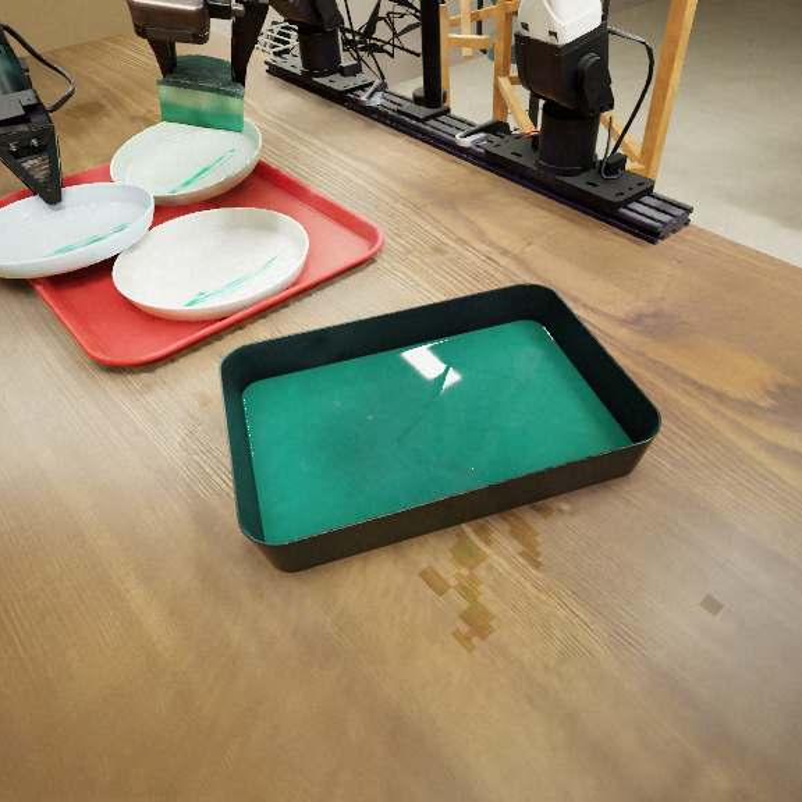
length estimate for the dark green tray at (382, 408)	10.8 in.
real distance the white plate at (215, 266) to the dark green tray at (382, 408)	10.8 in.
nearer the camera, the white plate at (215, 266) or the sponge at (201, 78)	The sponge.
